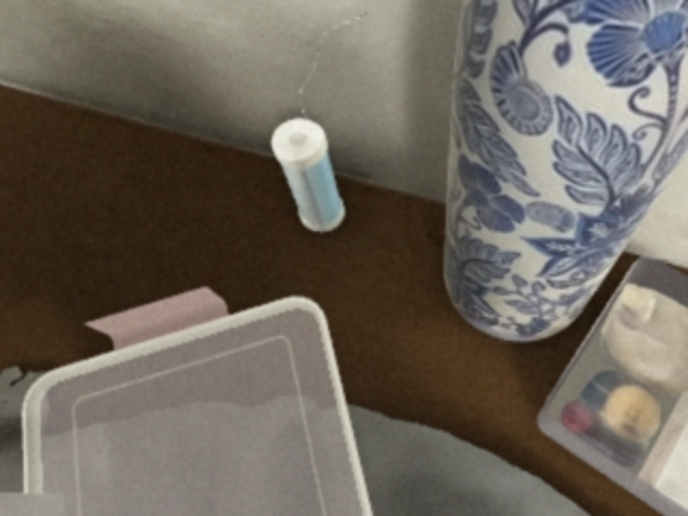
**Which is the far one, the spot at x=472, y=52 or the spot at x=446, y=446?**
The spot at x=446, y=446.

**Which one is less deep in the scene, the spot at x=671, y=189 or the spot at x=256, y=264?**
The spot at x=671, y=189.

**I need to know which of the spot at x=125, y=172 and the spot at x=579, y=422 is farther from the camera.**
The spot at x=125, y=172.

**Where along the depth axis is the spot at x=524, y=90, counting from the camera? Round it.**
13 cm.

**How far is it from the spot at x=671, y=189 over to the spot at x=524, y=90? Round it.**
15 cm.

